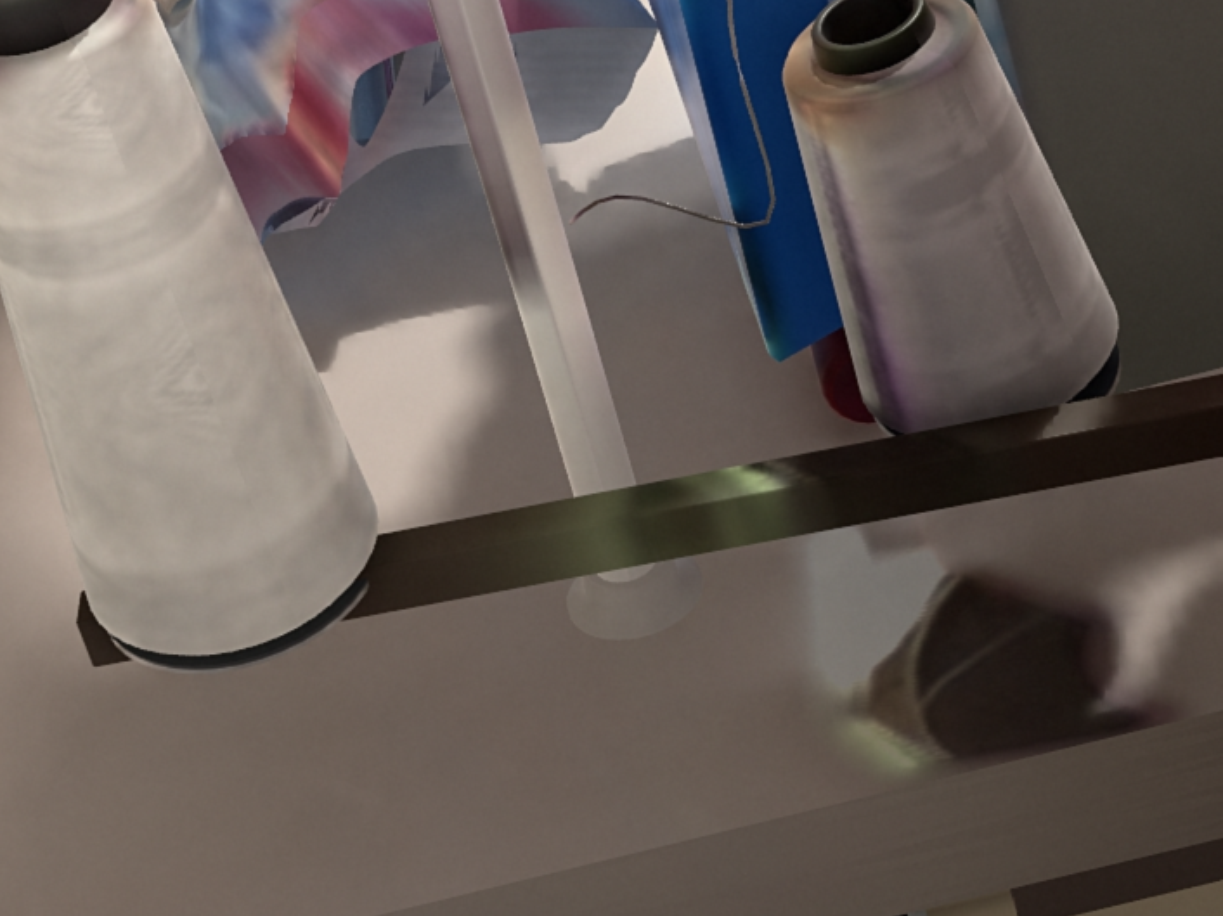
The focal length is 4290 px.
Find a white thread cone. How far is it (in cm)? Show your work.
Position in the image: (179, 433)
Edge pixels: (9, 321), (263, 249)
Size in pixels = √((263 - 9)² + (321 - 249)²) = 264 px
Physical size ≈ 6.1 cm
Distance from the camera = focal length × physical size / size in pixels = 4290 × 6.1 / 264 = 99.1 cm
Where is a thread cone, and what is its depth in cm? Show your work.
Position in the image: (927, 298)
Edge pixels: (819, 231), (1051, 172)
Size in pixels = √((1051 - 819)² + (231 - 172)²) = 239 px
Physical size ≈ 5.6 cm
Distance from the camera = focal length × physical size / size in pixels = 4290 × 5.6 / 239 = 100.5 cm
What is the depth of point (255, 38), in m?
1.238
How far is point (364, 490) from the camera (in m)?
1.036
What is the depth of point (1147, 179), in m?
1.159
